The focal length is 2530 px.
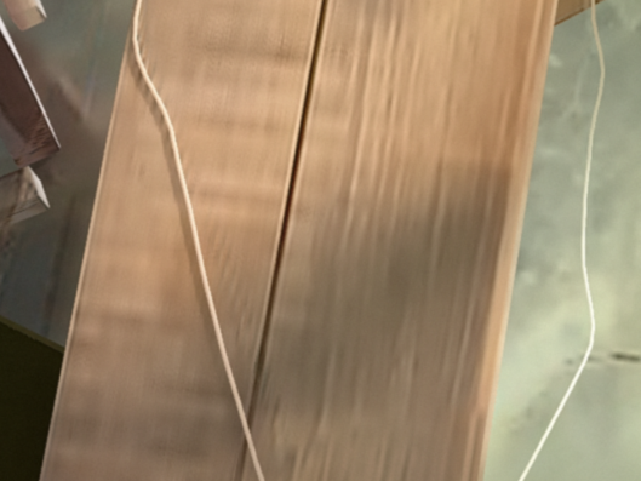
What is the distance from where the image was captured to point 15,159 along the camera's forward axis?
1597 mm

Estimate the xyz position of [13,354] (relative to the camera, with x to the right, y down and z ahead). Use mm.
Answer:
(-148, 55, 1221)

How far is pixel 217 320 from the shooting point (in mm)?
1141

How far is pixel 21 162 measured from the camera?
160.9 cm

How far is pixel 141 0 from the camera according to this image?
1.189 metres

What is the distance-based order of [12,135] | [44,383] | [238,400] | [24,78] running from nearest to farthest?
[238,400] → [44,383] → [24,78] → [12,135]

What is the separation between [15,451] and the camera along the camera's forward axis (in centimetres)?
120.7

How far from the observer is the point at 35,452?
3.955ft

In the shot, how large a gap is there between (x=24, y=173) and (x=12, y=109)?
72 millimetres

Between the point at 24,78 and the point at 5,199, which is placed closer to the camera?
the point at 24,78

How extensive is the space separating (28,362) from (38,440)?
0.127 feet

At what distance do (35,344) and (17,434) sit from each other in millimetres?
44

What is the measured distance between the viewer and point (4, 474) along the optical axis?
1205 millimetres

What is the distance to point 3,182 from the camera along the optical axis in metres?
1.554

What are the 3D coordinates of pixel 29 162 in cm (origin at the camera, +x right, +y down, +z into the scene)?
(-18.6, -5.0, 161.8)

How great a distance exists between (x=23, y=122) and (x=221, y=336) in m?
0.428

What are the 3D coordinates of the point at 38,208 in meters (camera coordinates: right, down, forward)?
(-0.175, -0.020, 1.568)

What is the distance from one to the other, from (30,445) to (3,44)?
266mm

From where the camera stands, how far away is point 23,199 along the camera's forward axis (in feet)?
5.084

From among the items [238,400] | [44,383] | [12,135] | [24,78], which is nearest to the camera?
[238,400]

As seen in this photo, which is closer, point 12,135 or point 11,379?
point 11,379

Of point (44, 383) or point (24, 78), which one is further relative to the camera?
point (24, 78)
